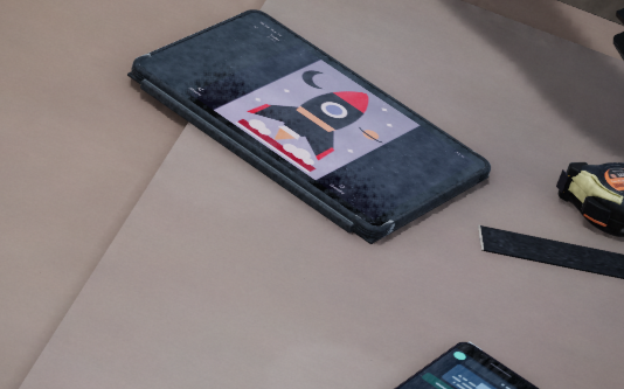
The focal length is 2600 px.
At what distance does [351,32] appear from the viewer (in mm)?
2227

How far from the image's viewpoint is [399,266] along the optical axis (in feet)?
6.45

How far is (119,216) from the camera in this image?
1.93m

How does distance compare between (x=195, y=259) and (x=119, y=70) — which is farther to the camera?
(x=119, y=70)

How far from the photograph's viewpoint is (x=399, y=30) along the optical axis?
7.382 ft

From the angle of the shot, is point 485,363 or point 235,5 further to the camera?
point 235,5

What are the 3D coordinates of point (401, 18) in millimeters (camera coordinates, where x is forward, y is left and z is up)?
(2269, -78, 154)

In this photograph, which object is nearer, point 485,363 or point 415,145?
point 485,363

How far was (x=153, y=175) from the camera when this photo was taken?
198.7cm

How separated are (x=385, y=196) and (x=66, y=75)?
275 millimetres

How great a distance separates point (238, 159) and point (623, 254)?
1.033 ft

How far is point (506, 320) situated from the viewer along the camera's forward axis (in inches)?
76.62

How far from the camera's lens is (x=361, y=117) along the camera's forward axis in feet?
6.88

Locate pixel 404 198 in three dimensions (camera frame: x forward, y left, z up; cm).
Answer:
(201.9, -7.2, -0.3)

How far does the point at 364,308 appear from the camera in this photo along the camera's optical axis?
190.9cm

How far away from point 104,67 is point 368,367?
0.39 meters

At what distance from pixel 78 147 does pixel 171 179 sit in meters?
0.08
